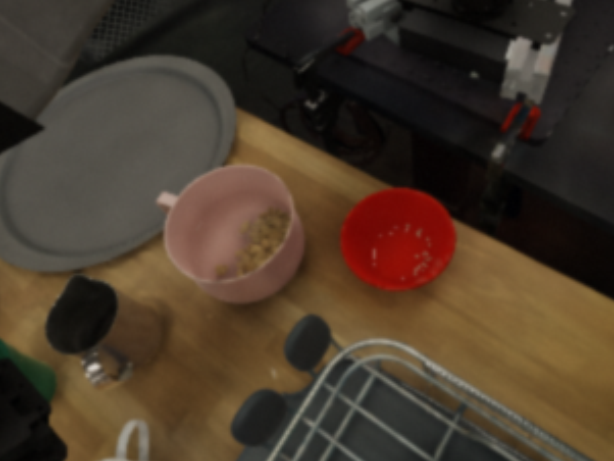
Between the metal jug seen at <117, 337> and the pink mug seen at <231, 198>, the one closer to the camera is the metal jug.
The depth of the red bowl seen at <402, 219> is 49 centimetres.
The red bowl seen at <402, 219> and the pink mug seen at <231, 198> sit about 19 centimetres from each other.
The depth gap between the surface at <245, 421> and the farther surface at <543, 41> is 15 centimetres.
The surface at <243, 457> is at a depth of 42 centimetres.
The segment joining the surface at <172, 154> and the metal jug seen at <117, 337> has a length of 26 centimetres.
